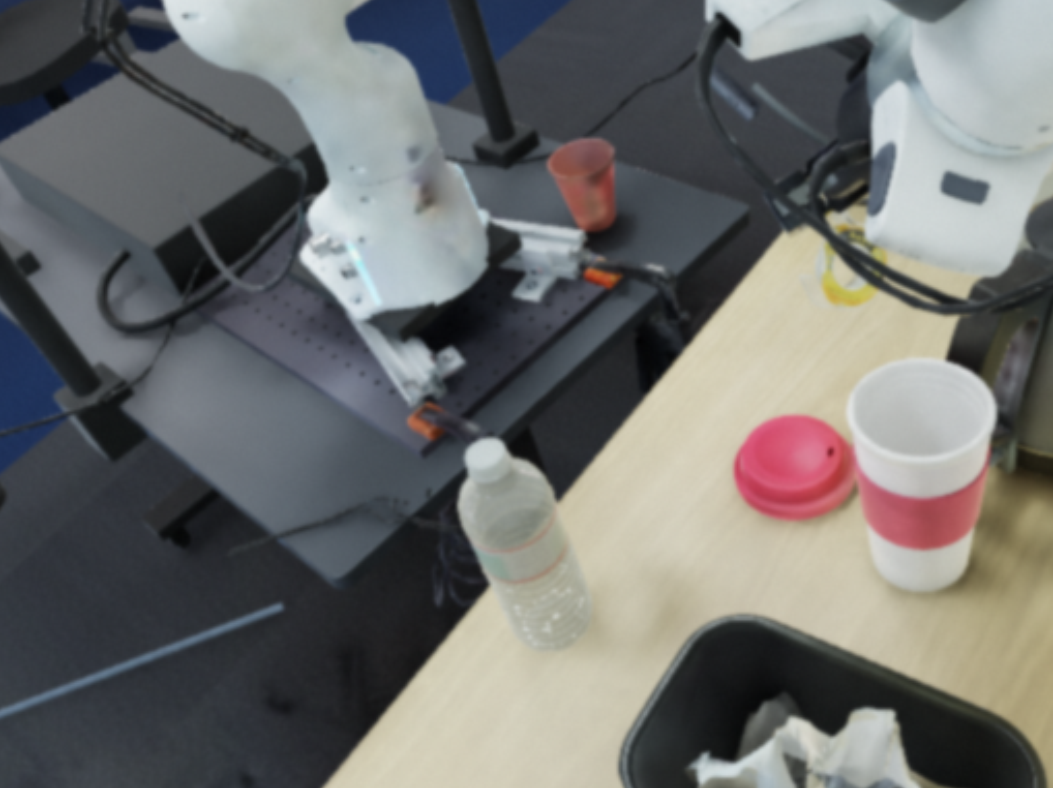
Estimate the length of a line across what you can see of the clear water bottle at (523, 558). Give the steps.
Physical span ≈ 6.2 cm
Endpoints: (484, 574), (570, 541)
Span in the image = √((570 - 484)² + (574 - 541)²) = 92 px
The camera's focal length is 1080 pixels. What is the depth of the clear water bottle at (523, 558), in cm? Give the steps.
Distance = focal length × physical span / span in the image = 1080 × 6.2 / 92 = 72.8 cm
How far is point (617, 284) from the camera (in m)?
1.144
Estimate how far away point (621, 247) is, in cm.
119.9
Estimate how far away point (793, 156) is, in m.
2.588
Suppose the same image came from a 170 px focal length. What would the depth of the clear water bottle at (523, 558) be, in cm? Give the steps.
Distance = focal length × physical span / span in the image = 170 × 6.2 / 92 = 11.5 cm
